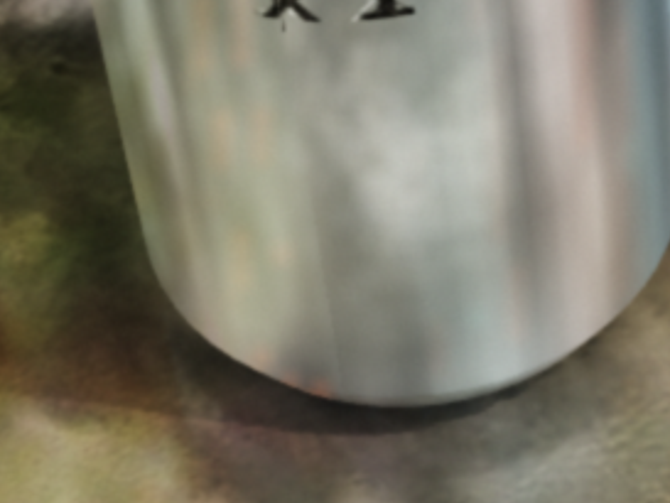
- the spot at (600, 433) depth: 31.9 centimetres
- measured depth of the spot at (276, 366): 31.8 centimetres
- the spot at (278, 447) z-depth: 32.2 centimetres
